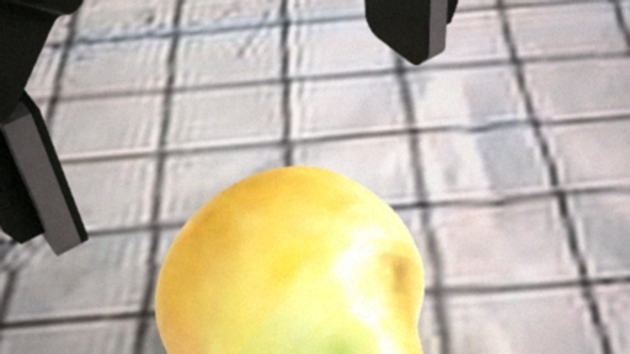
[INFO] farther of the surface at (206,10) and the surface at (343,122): The surface at (206,10).
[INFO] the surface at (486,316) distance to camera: 290 millimetres.
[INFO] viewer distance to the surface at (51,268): 316 millimetres.
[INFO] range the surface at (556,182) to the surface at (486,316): 66 millimetres.
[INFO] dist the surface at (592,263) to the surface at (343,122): 110 millimetres.
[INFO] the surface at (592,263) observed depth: 301 millimetres.
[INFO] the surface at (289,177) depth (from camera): 240 millimetres.
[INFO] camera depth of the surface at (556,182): 328 millimetres.
